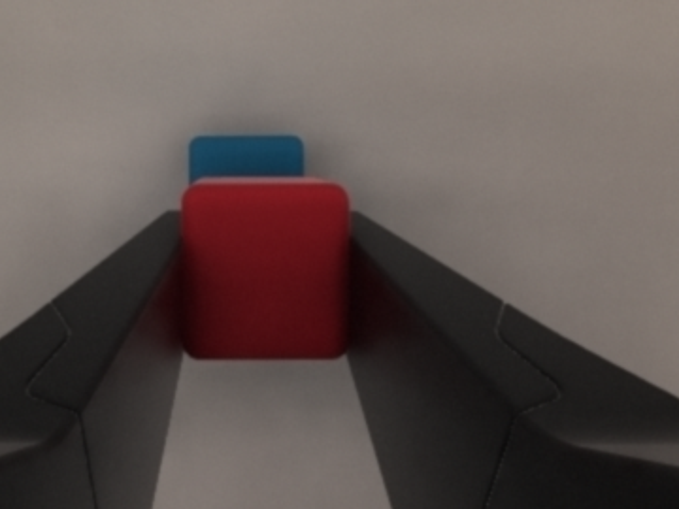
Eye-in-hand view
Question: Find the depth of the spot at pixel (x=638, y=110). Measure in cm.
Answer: Its depth is about 16.0 cm.

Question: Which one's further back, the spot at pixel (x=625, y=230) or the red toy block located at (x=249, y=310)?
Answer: It would be the spot at pixel (x=625, y=230).

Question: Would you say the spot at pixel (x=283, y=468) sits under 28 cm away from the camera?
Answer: yep

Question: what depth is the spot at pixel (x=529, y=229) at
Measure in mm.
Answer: I'd estimate 159 mm.

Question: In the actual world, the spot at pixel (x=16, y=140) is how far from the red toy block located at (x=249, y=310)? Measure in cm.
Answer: About 9.7 cm, straight-line.

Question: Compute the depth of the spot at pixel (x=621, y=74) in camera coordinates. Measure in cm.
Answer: 15.7 cm.

